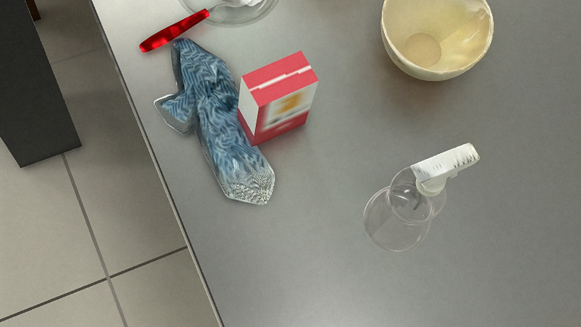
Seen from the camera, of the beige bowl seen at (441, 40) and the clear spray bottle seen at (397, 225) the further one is the beige bowl.
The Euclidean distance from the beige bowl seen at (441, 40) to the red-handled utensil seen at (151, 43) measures 380 millimetres.
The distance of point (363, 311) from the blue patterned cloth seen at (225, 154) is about 246 millimetres.
